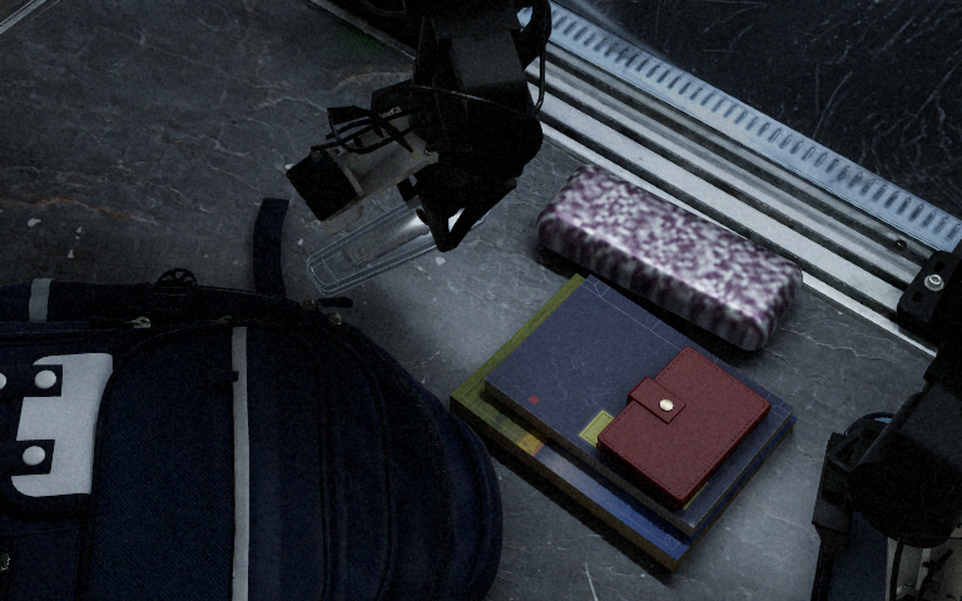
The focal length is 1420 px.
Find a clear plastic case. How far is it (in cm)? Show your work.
Location: (358, 257)
Edges: (359, 228), (382, 273)
Size in the image = sqrt((382 - 359)**2 + (273 - 228)**2) = 51 px
Physical size ~ 3.8 cm
Depth = focal length * physical size / size in the image = 1420 * 3.8 / 51 = 105.8 cm
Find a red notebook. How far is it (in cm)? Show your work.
Location: (685, 450)
Edges: (634, 388), (727, 459)
Size in the image = sqrt((727 - 634)**2 + (459 - 388)**2) = 117 px
Physical size ~ 8.1 cm
Depth = focal length * physical size / size in the image = 1420 * 8.1 / 117 = 98.3 cm
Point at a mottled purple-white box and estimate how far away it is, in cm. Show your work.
Location: (729, 277)
Edges: (553, 197), (785, 313)
Size in the image = sqrt((785 - 553)**2 + (313 - 197)**2) = 259 px
Physical size ~ 19.7 cm
Depth = focal length * physical size / size in the image = 1420 * 19.7 / 259 = 108.0 cm
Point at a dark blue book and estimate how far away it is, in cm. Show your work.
Location: (569, 406)
Edges: (538, 326), (744, 474)
Size in the image = sqrt((744 - 538)**2 + (474 - 326)**2) = 254 px
Physical size ~ 18.3 cm
Depth = focal length * physical size / size in the image = 1420 * 18.3 / 254 = 102.3 cm
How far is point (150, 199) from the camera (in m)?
1.143
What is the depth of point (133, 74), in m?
1.223
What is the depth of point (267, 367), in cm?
96.0
